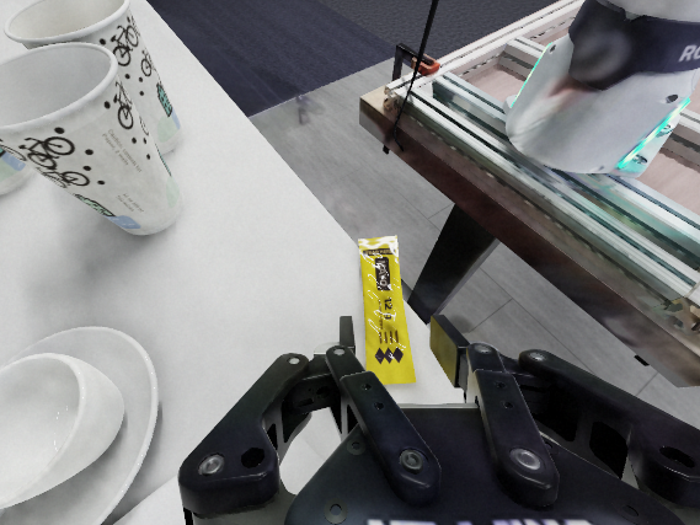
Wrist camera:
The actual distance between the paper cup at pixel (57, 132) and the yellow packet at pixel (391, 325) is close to 8.9 inches.
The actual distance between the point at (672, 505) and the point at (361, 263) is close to 6.9 inches.
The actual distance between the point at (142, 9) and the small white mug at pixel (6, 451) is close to 25.9 inches.
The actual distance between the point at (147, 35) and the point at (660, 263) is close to 29.5 inches.
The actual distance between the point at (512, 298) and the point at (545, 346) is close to 7.6 inches.
